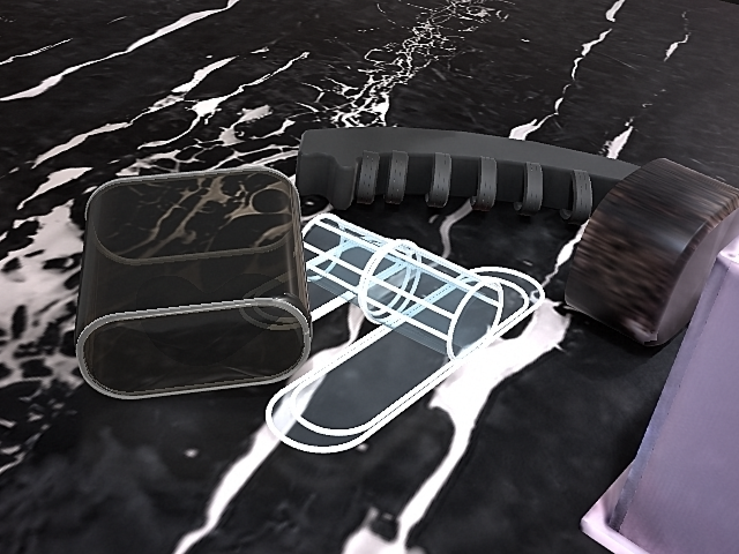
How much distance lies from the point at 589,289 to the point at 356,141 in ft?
0.261

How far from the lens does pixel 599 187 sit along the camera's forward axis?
0.241m

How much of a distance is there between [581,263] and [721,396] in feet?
0.220

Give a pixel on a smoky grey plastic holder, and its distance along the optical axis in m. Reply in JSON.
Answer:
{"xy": [243, 299], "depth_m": 0.155}

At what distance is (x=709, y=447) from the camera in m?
0.132

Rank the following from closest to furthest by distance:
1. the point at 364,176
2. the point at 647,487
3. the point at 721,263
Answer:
the point at 721,263 → the point at 647,487 → the point at 364,176

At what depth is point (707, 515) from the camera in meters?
0.137

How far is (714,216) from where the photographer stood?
184mm

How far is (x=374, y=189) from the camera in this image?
22.9 cm

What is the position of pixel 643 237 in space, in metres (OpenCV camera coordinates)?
(0.057, -0.008, 0.183)

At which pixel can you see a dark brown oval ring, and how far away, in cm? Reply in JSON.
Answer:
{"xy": [648, 257], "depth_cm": 18.2}

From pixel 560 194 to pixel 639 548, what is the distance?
119 mm

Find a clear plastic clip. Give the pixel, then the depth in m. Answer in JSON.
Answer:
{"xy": [435, 292], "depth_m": 0.173}

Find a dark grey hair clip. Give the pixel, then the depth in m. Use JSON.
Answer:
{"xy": [351, 158], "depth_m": 0.229}

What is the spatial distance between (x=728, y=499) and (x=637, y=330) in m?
0.060

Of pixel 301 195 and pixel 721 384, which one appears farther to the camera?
pixel 301 195

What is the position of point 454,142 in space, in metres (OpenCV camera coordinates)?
(0.024, -0.038, 0.246)

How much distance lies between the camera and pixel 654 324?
18.7 centimetres

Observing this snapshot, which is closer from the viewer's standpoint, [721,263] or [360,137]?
[721,263]

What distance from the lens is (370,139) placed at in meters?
0.241

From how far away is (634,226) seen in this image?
0.184 metres
